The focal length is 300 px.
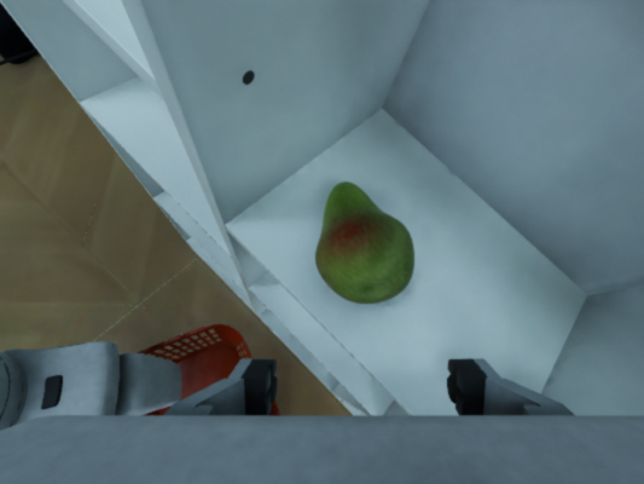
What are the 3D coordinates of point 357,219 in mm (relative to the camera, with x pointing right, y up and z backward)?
(22, 14, -182)

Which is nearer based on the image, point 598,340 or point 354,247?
point 354,247

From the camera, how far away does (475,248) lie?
0.257 meters

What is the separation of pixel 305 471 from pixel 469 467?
0.035m

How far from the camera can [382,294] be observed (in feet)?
0.588

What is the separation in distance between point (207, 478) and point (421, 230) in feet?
0.751

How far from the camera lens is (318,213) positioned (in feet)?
0.806

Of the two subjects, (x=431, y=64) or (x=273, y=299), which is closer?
(x=431, y=64)

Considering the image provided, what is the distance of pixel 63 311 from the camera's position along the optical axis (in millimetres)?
813

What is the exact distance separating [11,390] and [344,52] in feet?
1.015

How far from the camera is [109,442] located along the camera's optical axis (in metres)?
0.076

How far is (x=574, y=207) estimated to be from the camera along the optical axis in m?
0.237

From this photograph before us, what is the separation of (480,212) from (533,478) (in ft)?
0.825

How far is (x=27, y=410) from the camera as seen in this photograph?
22.2cm

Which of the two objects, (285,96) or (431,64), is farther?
(431,64)

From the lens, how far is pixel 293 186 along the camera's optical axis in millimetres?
251

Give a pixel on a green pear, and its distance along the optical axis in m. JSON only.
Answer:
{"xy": [373, 251], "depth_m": 0.171}

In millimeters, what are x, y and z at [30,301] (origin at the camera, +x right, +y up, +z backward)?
(-722, -149, -811)
